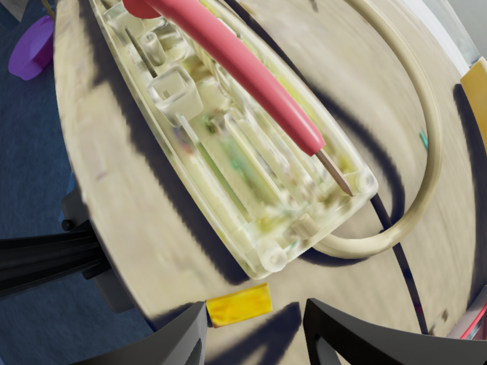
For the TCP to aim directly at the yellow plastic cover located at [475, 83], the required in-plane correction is 15.2 cm to the right and 11.0 cm up.
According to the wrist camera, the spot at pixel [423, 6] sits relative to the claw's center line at 24.1 cm up.
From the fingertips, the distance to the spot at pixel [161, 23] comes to 14.3 cm.
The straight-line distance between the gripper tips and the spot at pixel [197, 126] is 7.8 cm.
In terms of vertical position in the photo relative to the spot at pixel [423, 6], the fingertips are further down.
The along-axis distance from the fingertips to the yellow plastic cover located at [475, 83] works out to 1.4 cm.
